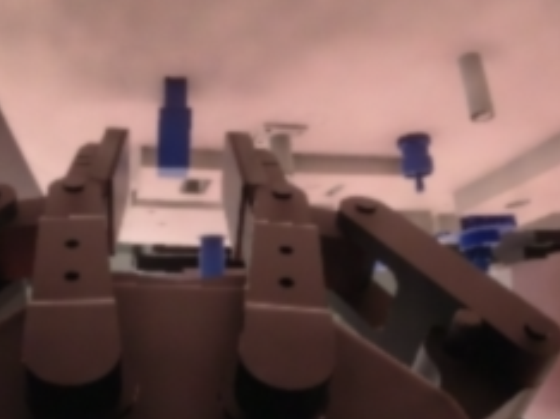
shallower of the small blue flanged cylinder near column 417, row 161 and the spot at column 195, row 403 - the spot at column 195, row 403
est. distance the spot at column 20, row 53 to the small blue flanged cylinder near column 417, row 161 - 14.7 centimetres
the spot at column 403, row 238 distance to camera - 10.6 centimetres
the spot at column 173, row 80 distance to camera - 14.4 centimetres
